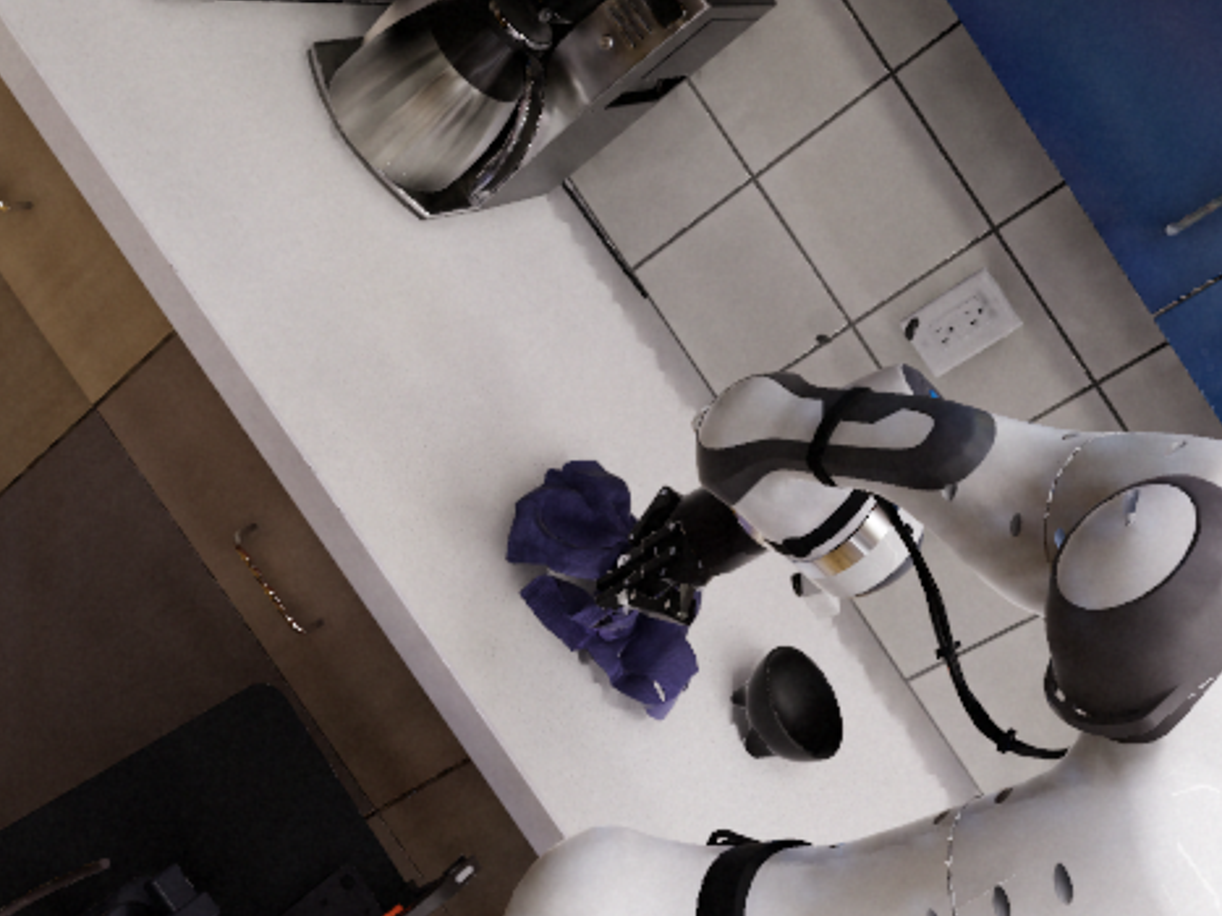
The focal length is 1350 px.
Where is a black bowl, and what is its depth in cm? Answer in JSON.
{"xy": [796, 705], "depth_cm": 140.9}
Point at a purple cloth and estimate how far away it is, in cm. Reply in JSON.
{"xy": [563, 532], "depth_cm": 126.2}
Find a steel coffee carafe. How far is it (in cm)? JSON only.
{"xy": [461, 90], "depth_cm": 127.7}
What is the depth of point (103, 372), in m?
1.172
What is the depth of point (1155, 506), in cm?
56.5
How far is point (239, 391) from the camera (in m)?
1.085
